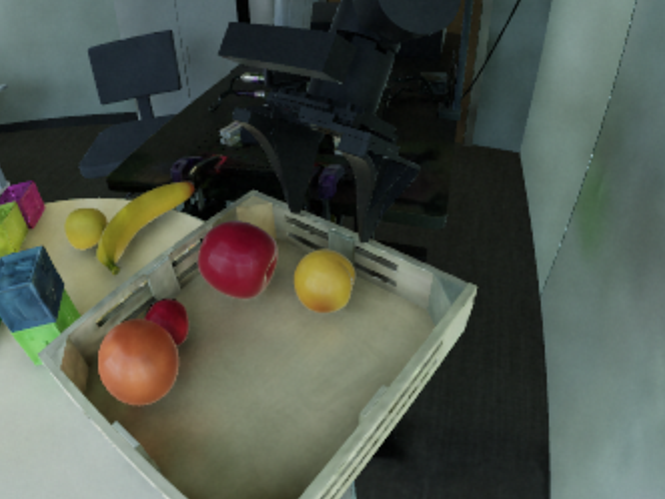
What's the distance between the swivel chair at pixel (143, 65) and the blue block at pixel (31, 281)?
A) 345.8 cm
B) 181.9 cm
B
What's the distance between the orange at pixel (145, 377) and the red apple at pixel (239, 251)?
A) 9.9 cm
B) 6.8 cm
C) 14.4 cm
C
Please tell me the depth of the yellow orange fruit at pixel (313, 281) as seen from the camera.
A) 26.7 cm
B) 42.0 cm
B
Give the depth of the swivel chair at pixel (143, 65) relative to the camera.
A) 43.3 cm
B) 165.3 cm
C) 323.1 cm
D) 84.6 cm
B
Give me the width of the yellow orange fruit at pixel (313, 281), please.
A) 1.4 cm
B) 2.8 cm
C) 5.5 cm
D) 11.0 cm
C
